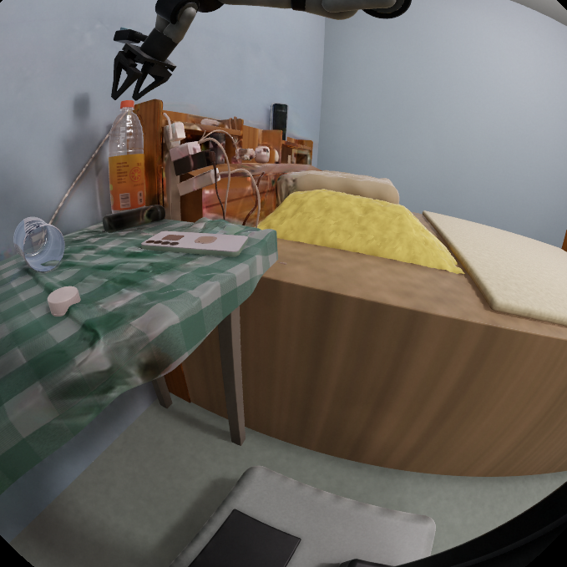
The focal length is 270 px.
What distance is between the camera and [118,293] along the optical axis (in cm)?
25.2

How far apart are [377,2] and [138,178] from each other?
55.6 centimetres

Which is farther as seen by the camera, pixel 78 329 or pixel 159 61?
pixel 159 61

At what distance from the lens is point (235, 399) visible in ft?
2.025

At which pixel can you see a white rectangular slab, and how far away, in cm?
(174, 240), 39.2 cm

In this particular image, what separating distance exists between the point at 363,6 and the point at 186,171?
0.452 meters

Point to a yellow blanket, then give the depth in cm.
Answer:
(340, 217), 73.6 cm

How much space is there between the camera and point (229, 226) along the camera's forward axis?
478 millimetres

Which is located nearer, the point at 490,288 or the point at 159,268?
the point at 159,268

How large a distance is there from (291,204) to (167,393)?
76.4 cm

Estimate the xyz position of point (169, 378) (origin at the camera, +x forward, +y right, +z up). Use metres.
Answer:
(0.842, -0.398, -0.340)

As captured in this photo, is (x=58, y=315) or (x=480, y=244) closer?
(x=58, y=315)

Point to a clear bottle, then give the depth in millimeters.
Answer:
[127, 192], 481 millimeters

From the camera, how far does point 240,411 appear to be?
0.661 meters

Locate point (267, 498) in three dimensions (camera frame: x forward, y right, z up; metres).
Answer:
(0.431, -0.031, -0.453)

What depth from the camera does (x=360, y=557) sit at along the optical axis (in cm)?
30.2

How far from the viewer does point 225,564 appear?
0.928 ft

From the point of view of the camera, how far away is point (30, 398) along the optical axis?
0.366ft

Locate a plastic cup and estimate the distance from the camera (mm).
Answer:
[37, 237], 313 mm

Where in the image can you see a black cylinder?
(156, 214)

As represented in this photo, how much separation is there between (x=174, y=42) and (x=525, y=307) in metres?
0.841

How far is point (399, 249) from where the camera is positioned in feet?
2.187
